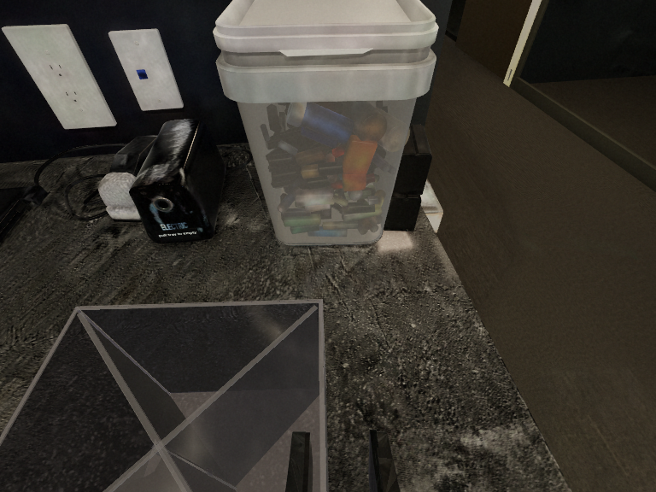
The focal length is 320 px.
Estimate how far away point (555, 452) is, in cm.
100.4
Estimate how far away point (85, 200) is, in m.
0.488
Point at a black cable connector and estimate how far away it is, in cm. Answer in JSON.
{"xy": [32, 193], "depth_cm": 46.7}
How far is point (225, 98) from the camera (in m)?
0.560
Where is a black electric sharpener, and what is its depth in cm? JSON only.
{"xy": [179, 160], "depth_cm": 40.2}
